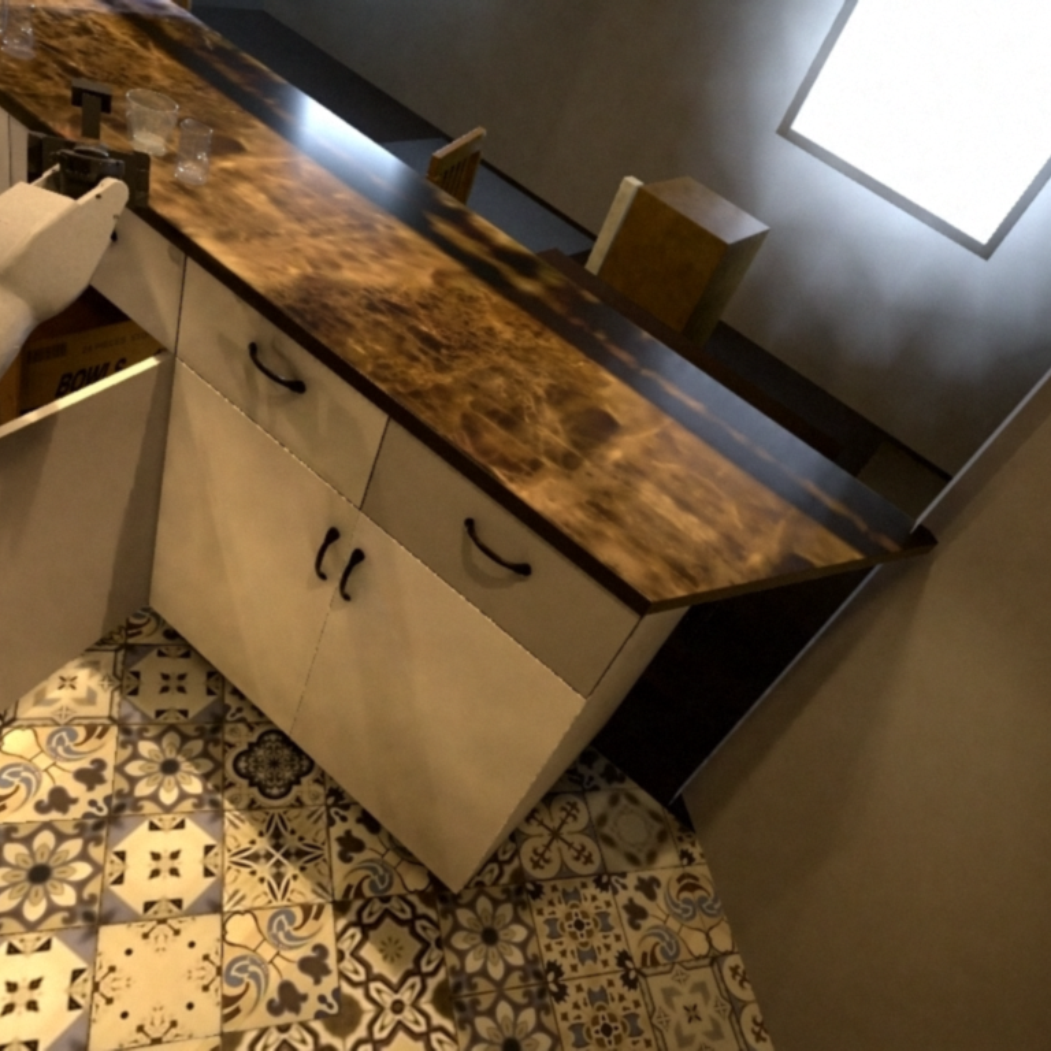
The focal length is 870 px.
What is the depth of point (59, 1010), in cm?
140.8
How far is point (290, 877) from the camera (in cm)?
169.1
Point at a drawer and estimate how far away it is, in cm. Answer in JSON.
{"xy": [486, 563], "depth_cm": 128.8}
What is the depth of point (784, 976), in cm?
179.6
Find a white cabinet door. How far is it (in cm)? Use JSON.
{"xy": [270, 608], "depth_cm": 165.3}
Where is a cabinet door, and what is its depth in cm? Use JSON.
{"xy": [474, 743], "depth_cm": 147.8}
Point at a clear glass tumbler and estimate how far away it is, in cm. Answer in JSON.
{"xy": [141, 114], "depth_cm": 143.1}
